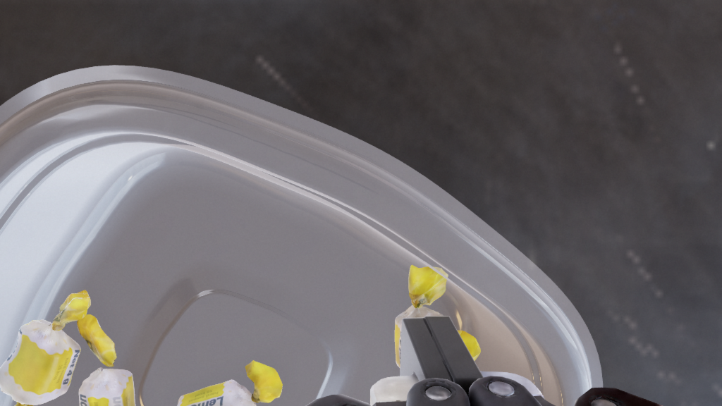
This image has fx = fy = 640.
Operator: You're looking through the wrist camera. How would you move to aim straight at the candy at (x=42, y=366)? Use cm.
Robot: 10.7 left, 1.2 down
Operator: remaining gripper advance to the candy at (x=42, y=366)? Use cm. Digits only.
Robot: 2.1
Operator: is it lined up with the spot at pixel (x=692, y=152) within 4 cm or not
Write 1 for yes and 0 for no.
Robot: 0
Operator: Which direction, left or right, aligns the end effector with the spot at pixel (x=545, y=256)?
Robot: right
